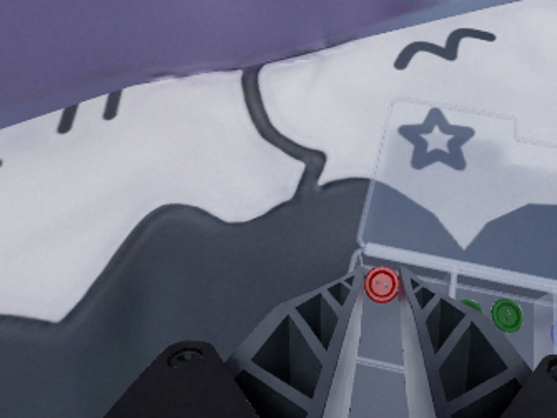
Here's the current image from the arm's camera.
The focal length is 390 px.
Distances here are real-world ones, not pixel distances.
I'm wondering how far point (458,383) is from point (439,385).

1.8 centimeters

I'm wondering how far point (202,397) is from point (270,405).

1.5 centimeters

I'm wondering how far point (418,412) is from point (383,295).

5.1 centimeters

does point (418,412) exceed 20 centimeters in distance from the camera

No

